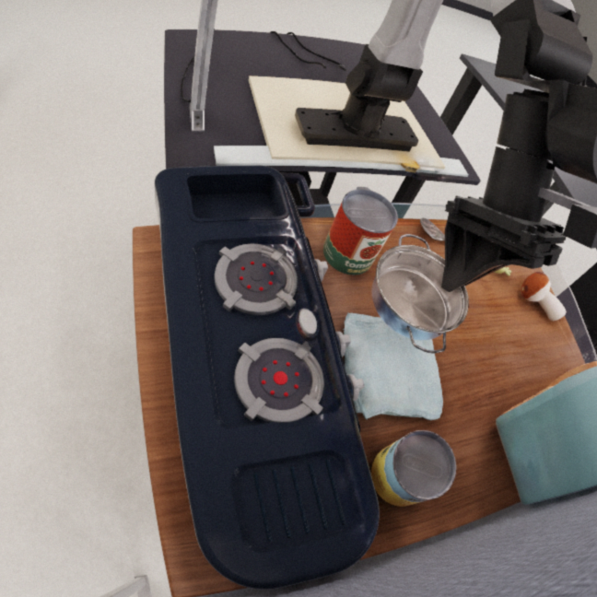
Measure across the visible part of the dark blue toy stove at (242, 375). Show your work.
Physical size ≈ 15.8 cm
Opposite edges: (173, 384), (343, 363)
Size in pixels = √((343 − 173)² + (384 − 363)²) = 171 px
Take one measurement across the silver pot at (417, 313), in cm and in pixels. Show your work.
Physical size ≈ 9.8 cm
Opposite edges: (380, 258), (454, 328)
Size in pixels = √((454 − 380)² + (328 − 258)²) = 102 px
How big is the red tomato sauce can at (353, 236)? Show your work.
Physical size ≈ 10.3 cm
Opposite edges: (335, 268), (379, 194)
Size in pixels = √((379 − 335)² + (268 − 194)²) = 86 px
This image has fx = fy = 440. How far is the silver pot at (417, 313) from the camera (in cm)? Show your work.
Depth = focal length × physical size ÷ size in pixels = 440 × 9.8 ÷ 102 = 42.3 cm
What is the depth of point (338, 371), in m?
0.41
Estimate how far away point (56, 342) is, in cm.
107.2
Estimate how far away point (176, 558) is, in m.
0.34
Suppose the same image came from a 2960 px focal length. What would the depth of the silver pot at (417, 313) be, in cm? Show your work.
Depth = focal length × physical size ÷ size in pixels = 2960 × 9.8 ÷ 102 = 284.4 cm
